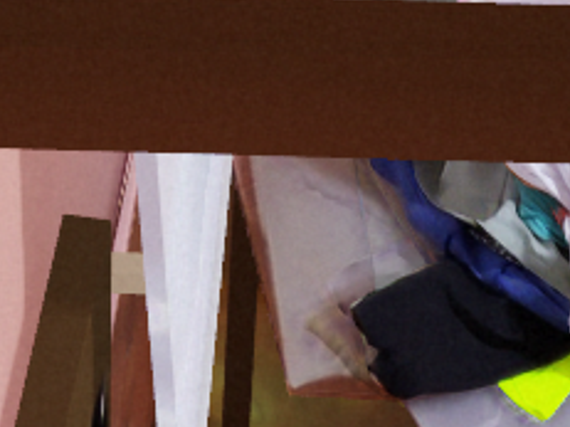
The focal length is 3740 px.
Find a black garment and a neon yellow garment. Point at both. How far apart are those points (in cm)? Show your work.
Black garment: at (425, 314), depth: about 438.1 cm
Neon yellow garment: at (546, 386), depth: about 435.1 cm
Difference in the image plane: about 16.1 cm
Depth difference = 438.1 - 435.1 = 3.0 cm
Straight-line distance = sqrt(difference in the image plane^2 + depth difference^2) = sqrt(16.1^2 + 3.0^2) = 16.4 cm
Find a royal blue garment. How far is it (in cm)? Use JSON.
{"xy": [507, 282], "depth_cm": 438.4}
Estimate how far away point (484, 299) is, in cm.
438.7
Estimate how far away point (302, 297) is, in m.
4.449
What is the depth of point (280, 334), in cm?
441.3
